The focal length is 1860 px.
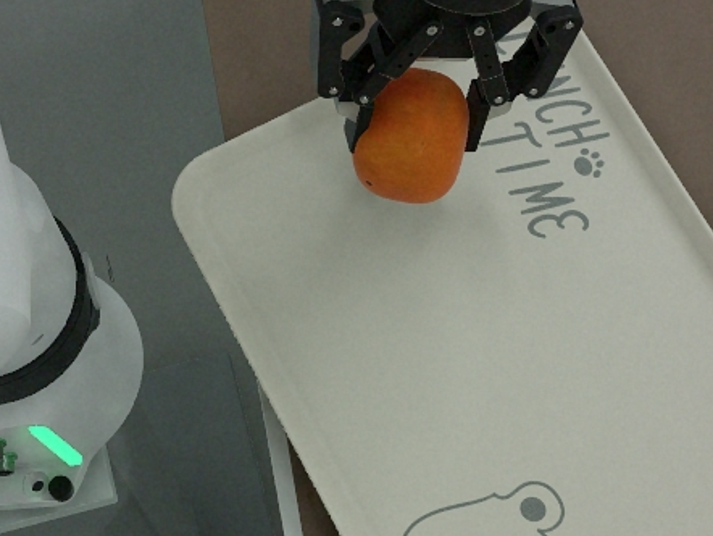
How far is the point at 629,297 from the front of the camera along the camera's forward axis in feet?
3.431

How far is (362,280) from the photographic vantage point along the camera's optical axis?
1.056 metres

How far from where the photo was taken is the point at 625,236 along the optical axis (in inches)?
41.72

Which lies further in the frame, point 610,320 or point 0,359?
point 610,320

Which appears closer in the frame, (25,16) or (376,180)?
(376,180)

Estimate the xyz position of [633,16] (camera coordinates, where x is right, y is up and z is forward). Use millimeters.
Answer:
(169, 153, 1135)

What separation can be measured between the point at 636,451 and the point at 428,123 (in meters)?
0.212

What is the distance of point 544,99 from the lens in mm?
1094

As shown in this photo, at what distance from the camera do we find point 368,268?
1059 mm

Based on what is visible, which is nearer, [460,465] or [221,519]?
[460,465]

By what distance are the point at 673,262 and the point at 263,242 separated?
0.234m

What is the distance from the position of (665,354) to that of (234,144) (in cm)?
27.5

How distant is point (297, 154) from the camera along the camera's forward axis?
42.80 inches

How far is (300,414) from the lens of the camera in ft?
3.370

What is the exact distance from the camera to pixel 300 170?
1.083m

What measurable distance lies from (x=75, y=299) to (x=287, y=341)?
12.4 centimetres

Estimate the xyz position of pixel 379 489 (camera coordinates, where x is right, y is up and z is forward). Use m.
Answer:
(0.013, -0.121, 1.011)

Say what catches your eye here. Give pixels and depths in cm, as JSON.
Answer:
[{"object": "orange fruit", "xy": [399, 154], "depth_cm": 98.6}]
